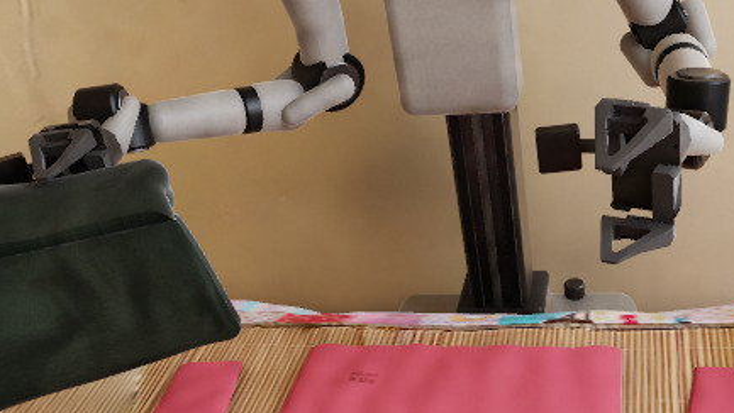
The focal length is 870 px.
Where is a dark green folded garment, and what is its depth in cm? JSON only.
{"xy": [66, 254], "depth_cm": 80.4}
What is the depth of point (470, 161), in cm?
139.5
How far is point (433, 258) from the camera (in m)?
1.835
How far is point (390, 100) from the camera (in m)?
1.653
